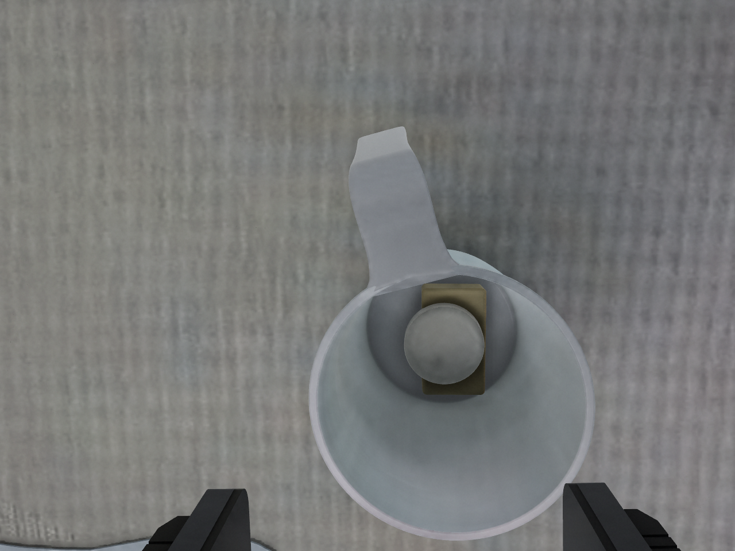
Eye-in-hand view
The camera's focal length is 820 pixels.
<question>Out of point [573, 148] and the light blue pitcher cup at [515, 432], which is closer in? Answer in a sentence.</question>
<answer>The light blue pitcher cup at [515, 432] is closer to the camera.</answer>
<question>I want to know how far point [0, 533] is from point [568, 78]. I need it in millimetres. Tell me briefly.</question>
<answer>Best guess: 307 millimeters.</answer>
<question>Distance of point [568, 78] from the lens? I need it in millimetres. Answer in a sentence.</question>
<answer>Its depth is about 314 millimeters.</answer>
